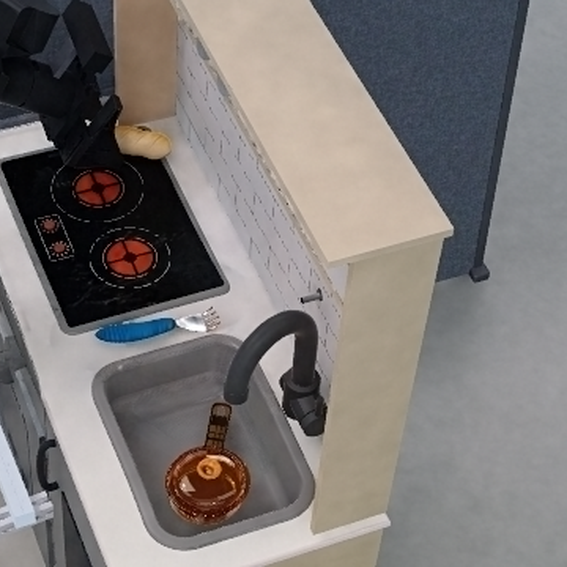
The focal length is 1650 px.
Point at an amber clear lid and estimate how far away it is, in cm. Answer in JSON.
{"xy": [194, 479], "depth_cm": 169.1}
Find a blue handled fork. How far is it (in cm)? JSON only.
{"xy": [129, 328], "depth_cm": 177.1}
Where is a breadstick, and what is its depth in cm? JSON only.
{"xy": [150, 150], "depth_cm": 193.9}
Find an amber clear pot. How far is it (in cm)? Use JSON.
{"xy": [222, 422], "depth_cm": 175.6}
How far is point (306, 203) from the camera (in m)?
1.32
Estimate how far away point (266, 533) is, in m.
1.63
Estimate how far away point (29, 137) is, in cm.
197.2
